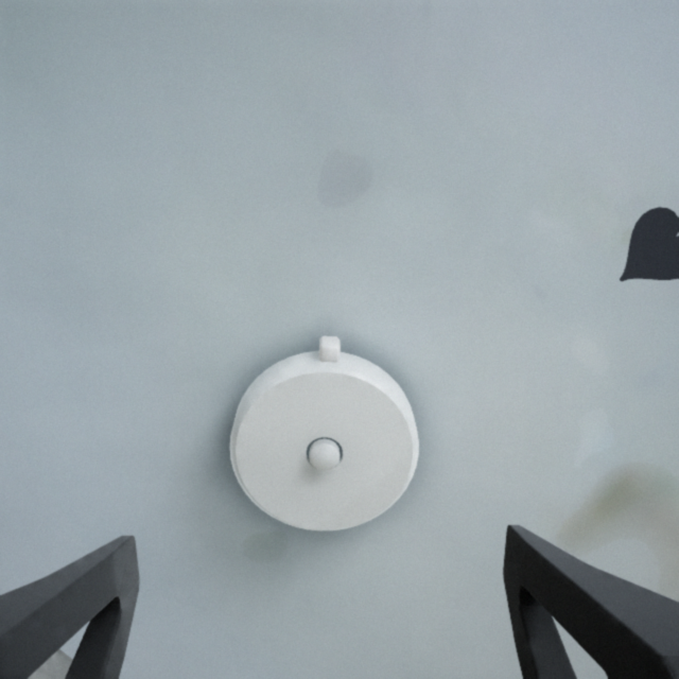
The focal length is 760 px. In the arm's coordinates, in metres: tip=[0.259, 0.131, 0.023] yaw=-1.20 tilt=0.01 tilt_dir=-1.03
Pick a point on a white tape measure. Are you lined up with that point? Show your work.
White tape measure: pixel (281, 429)
Where the gripper would land: (323, 417)
Error right in the image ≈ -0.012 m
Error up in the image ≈ 0.004 m
Image right, in the arm's axes = (cos(yaw), sin(yaw)) = (cos(-1.20), sin(-1.20)) = (0.362, -0.932)
Image up, in the arm's axes = (-sin(yaw), cos(yaw)) = (0.932, 0.362)
Move = error right · image right + error up · image up = -0.012 · (0.362, -0.932) + 0.004 · (0.932, 0.362) = (-0.001, 0.013) m
New position = tip + move = (0.259, 0.131) + (-0.001, 0.013) = (0.258, 0.144) m
Distance to move = √((-0.001)² + 0.013²) = 0.013 m
Lined up (within 0.02 m)? 0.013 < 0.02, so yes
